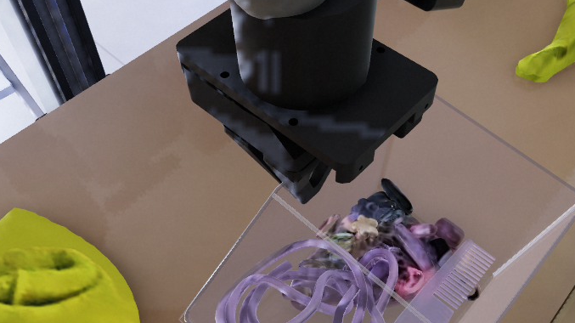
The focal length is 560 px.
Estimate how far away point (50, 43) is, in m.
0.871
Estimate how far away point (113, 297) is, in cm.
35.2
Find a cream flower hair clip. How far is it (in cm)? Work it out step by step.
Position in the image: (360, 224)
Edges: (357, 218), (375, 237)
Size in pixels = √((375 − 357)² + (237 − 218)²) = 26 px
Real size ≈ 1.7 cm
Depth = focal length × real size / size in pixels = 560 × 1.7 / 26 = 36.6 cm
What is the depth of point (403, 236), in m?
0.389
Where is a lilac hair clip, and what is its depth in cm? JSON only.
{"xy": [401, 230], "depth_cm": 39.1}
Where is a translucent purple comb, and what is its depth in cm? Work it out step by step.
Position in the image: (422, 298)
Edges: (439, 270), (468, 294)
Size in pixels = √((468 − 439)² + (294 − 270)²) = 38 px
Real size ≈ 2.4 cm
Depth = focal length × real size / size in pixels = 560 × 2.4 / 38 = 35.4 cm
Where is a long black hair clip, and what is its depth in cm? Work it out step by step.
Position in the image: (401, 198)
Edges: (381, 180), (412, 211)
Size in pixels = √((412 − 381)² + (211 − 180)²) = 44 px
Real size ≈ 3.3 cm
Depth = focal length × real size / size in pixels = 560 × 3.3 / 44 = 42.0 cm
